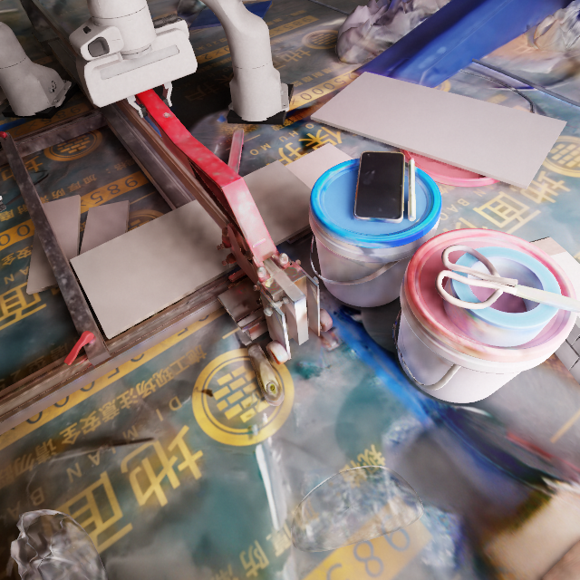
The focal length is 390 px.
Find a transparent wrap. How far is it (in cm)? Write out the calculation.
Pixel: (378, 503)
Edges: (290, 527), (412, 487)
Span in pixels = √((412 − 290)² + (527 − 487)²) = 128 px
Physical span ≈ 18.0 cm
Depth = focal length × physical span ÷ span in pixels = 390 × 18.0 ÷ 128 = 54.8 cm
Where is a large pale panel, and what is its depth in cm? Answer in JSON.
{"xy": [521, 139], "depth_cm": 97.8}
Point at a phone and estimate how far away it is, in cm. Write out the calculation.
Pixel: (380, 174)
Edges: (356, 185), (404, 188)
Span in pixels = √((404 − 356)² + (188 − 185)²) = 48 px
Physical span ≈ 7.7 cm
Depth = focal length × physical span ÷ span in pixels = 390 × 7.7 ÷ 48 = 62.6 cm
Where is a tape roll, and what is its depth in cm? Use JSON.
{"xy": [509, 332], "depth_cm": 44.6}
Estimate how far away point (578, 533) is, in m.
0.513
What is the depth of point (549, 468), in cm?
56.1
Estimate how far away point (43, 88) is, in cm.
123.2
